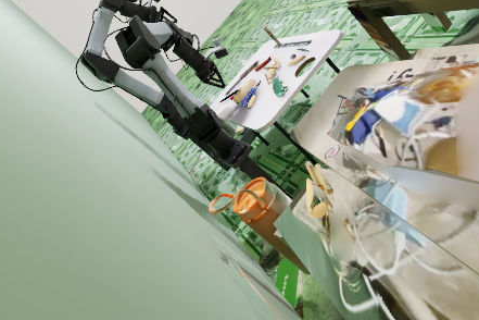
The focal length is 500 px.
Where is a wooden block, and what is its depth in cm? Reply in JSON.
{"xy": [248, 88], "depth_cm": 170.1}
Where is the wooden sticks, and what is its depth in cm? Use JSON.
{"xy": [323, 183], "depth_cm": 100.2}
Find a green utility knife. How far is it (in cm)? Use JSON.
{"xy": [278, 82], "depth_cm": 151.9}
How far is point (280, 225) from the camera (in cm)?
108.8
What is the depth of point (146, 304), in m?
0.47
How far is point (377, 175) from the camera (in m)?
0.93
